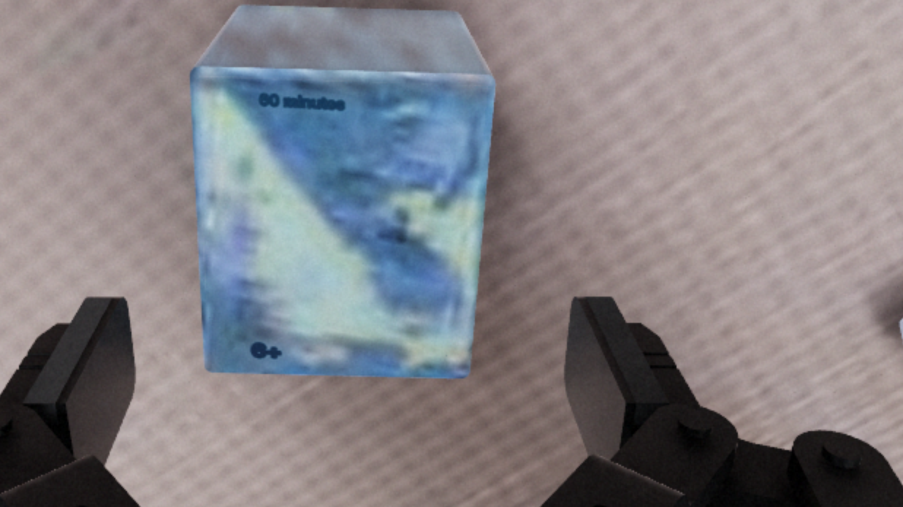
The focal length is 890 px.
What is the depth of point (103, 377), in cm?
15.5
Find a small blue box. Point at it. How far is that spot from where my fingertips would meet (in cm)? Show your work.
Where the fingertips would meet: pixel (350, 323), depth ≈ 17.9 cm
Small blue box: pixel (367, 214), depth ≈ 21.1 cm
Ahead = object depth − fingertip depth = 21.1 − 17.9 = 3.2 cm
Right of the fingertips ≈ 0.4 cm
Down from the fingertips ≈ -2.2 cm
Total distance = √(ahead² + right² + down²) = √(3.2² + 0.4² + (-2.2)²) = 3.9 cm
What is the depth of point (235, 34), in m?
0.23
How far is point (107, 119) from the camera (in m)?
0.29
